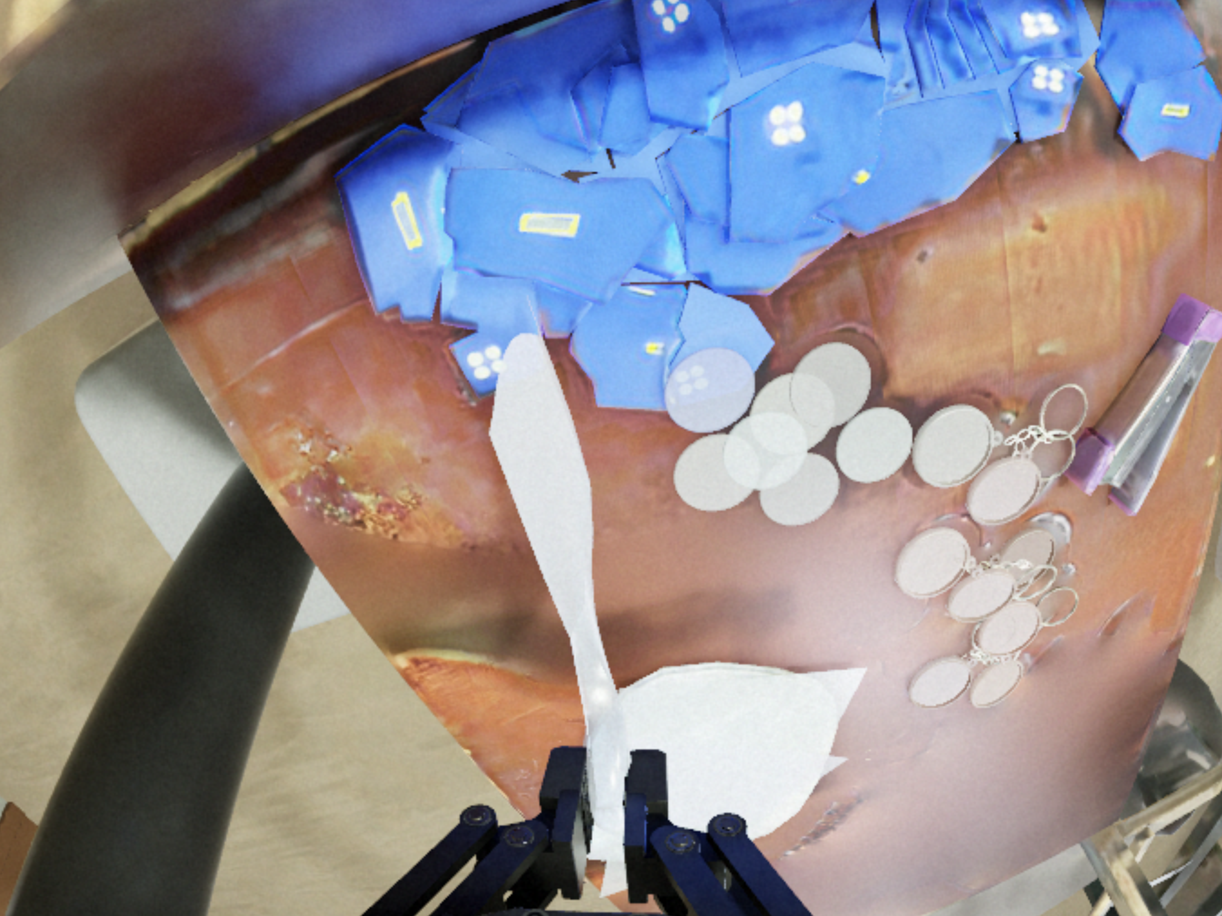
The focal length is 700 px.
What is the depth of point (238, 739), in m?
0.424
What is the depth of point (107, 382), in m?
0.659
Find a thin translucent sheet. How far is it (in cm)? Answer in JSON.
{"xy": [554, 457], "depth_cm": 15.5}
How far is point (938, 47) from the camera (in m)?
0.203
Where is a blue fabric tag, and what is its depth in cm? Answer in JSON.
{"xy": [697, 178], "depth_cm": 22.3}
